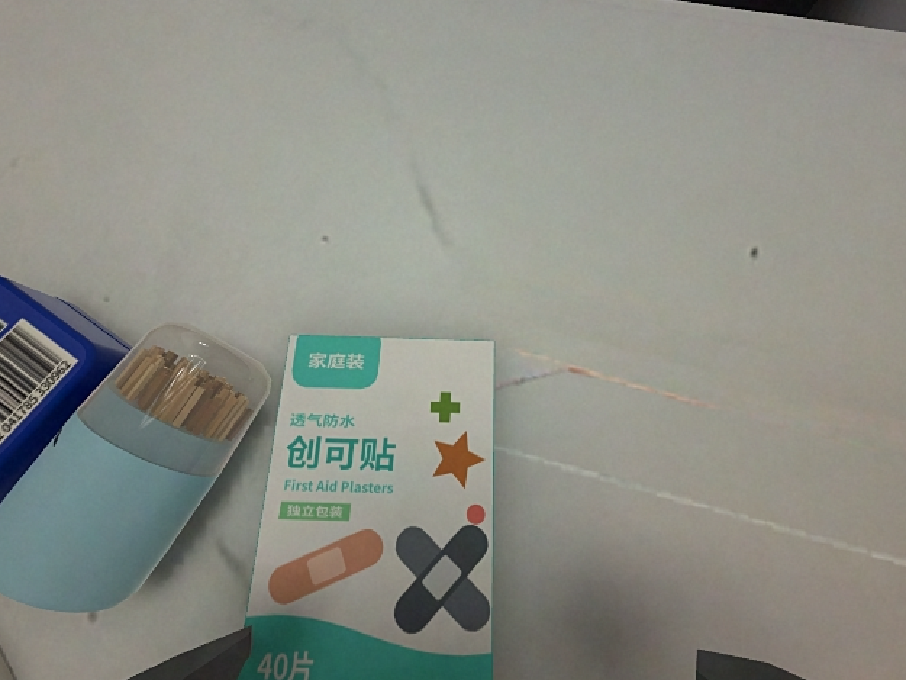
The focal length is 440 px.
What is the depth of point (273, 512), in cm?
12.7
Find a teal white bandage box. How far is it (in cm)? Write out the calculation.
Pixel: (379, 547)
Opposite edges: (261, 519), (494, 525)
Apparent size = √((494 - 261)² + (525 - 519)²) = 233 px
Real size ≈ 6.6 cm
Depth = focal length × real size / apparent size = 440 × 6.6 / 233 = 12.5 cm
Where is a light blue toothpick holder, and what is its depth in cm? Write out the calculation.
Pixel: (71, 503)
Opposite edges: (23, 475), (154, 567)
Apparent size = √((154 - 23)² + (567 - 475)²) = 160 px
Real size ≈ 4.3 cm
Depth = focal length × real size / apparent size = 440 × 4.3 / 160 = 11.8 cm
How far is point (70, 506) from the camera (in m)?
0.12
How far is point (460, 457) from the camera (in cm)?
13.2
